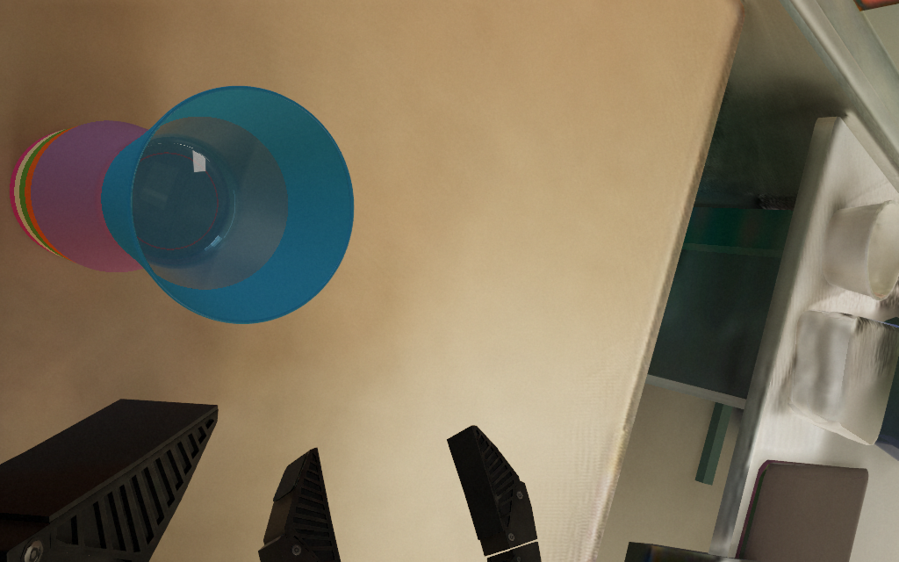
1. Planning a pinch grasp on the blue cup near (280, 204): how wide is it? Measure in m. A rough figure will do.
Best guess: 0.09 m.
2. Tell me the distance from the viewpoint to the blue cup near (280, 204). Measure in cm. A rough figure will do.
The blue cup near (280, 204) sits about 27 cm away.
